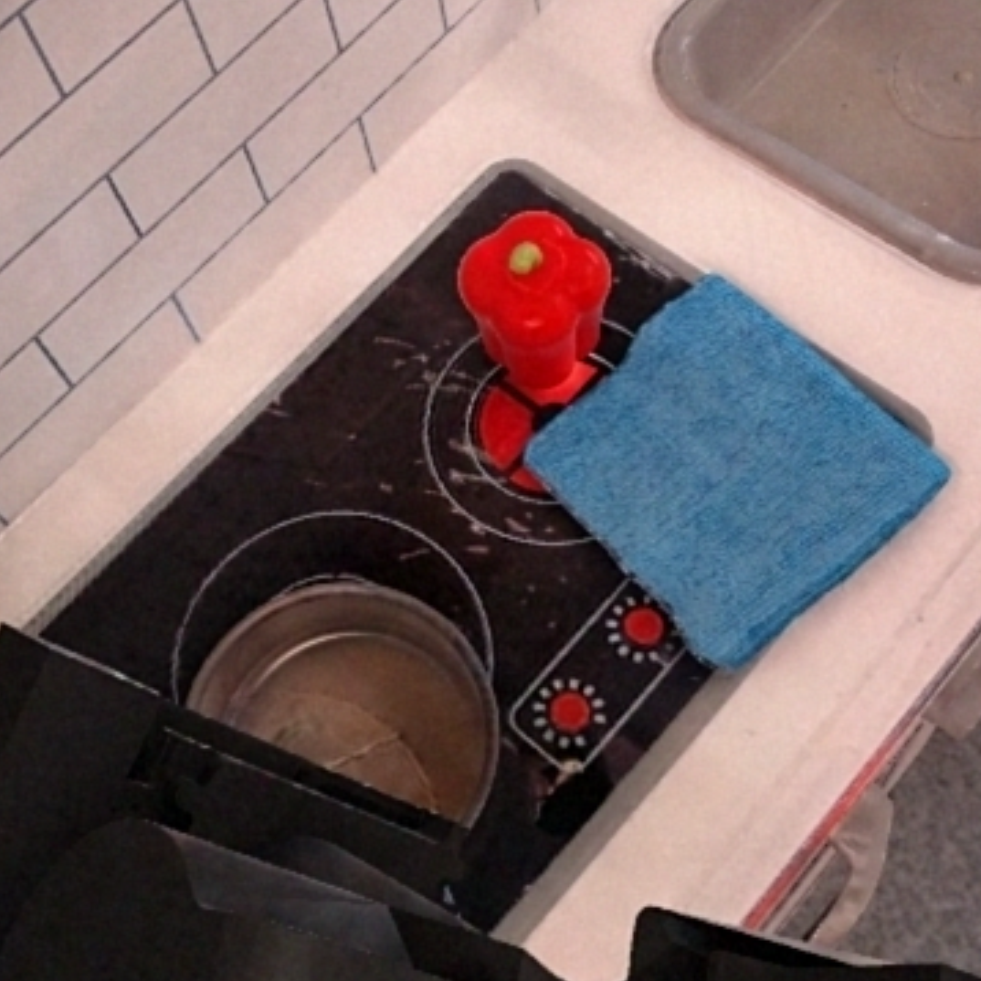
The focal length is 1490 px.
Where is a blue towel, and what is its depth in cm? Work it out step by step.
Pixel: (806, 464)
Opposite edges: (622, 361), (843, 583)
Span in pixels = √((843 - 622)² + (583 - 361)²) = 313 px
Physical span ≈ 10.5 cm
Depth = focal length · physical span / span in pixels = 1490 · 10.5 / 313 = 50.0 cm
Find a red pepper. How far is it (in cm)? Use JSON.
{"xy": [524, 330], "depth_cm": 48.2}
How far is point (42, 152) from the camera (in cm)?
44.5
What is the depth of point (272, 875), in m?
0.230
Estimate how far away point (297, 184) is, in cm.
55.7
